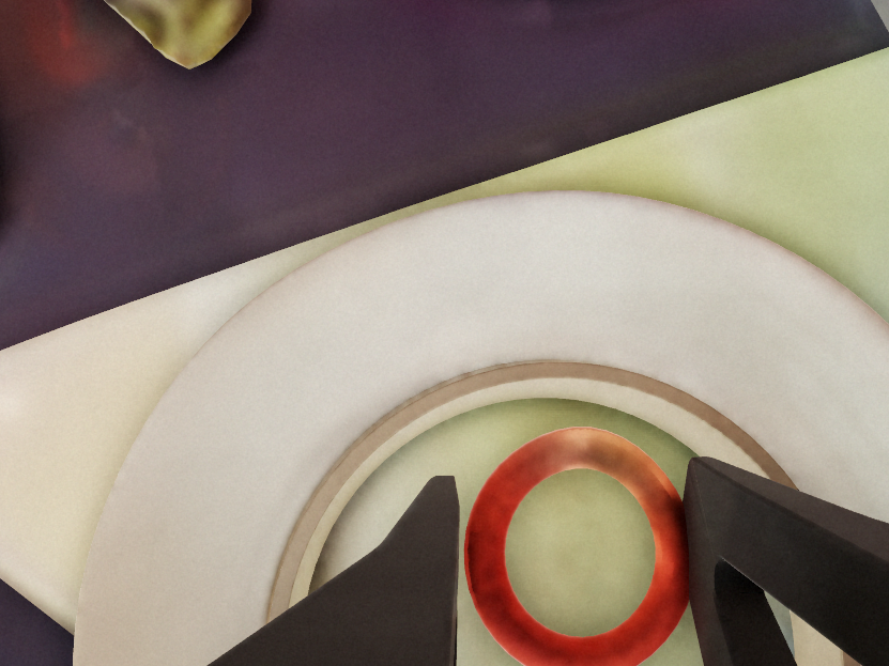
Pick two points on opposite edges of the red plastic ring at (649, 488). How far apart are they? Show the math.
True size: about 2.9 cm
Edge pixels: (464, 554), (688, 554)
Apparent size = 688 - 464 = 224 px
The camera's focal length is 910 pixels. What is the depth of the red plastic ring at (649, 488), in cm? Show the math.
Distance = focal length * true size / apparent size = 910 * 2.9 / 224 = 11.8 cm
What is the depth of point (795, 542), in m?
0.087
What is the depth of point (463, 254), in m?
0.144
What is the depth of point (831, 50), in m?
0.170
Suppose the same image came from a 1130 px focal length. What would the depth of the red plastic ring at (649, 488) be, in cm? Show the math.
Distance = focal length * true size / apparent size = 1130 * 2.9 / 224 = 14.6 cm
